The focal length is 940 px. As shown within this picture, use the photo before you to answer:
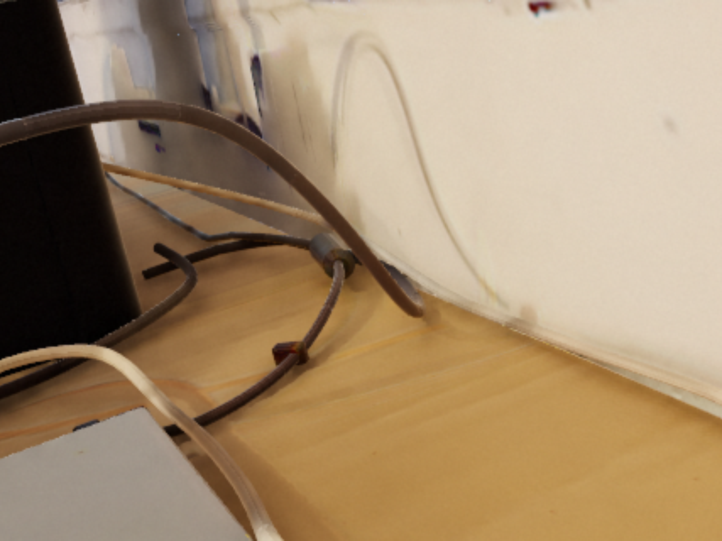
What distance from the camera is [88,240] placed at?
372mm

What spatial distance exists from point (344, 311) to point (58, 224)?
11.7 cm

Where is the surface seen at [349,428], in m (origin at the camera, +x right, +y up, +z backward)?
(-0.003, -0.046, -0.274)

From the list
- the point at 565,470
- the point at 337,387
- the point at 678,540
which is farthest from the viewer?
the point at 337,387

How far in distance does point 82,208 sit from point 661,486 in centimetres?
24.7

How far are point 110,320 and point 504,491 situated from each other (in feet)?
0.687

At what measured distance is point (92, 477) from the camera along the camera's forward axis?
0.749 ft

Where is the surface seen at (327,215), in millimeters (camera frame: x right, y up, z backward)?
(-10, 16, -276)

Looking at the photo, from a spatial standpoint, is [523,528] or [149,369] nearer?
[523,528]

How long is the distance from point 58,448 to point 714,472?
0.542 ft

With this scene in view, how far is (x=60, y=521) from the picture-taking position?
0.692ft

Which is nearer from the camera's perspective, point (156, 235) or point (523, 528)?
point (523, 528)

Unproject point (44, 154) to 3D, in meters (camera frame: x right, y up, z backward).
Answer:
(-0.121, 0.044, -0.356)

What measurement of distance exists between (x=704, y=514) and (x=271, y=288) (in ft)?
0.798

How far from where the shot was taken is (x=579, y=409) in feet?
0.852

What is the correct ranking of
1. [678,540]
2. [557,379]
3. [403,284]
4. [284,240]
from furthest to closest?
[284,240]
[403,284]
[557,379]
[678,540]

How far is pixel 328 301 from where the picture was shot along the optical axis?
34.5 cm

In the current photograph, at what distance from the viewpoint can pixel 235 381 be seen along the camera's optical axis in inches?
12.71

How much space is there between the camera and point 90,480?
0.744ft

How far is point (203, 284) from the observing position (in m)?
0.439

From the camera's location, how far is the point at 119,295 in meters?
0.386

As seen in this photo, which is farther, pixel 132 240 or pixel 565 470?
pixel 132 240

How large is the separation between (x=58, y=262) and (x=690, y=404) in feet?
0.791
